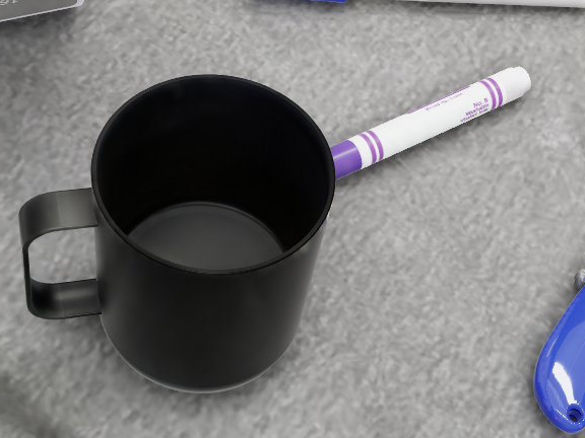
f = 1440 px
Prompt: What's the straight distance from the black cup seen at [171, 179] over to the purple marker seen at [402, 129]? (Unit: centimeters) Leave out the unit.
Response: 11.8

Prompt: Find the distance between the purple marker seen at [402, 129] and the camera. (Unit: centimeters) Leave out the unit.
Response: 61.7

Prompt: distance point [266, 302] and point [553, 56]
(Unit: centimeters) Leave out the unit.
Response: 24.4

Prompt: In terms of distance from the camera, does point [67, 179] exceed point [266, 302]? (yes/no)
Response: Yes.

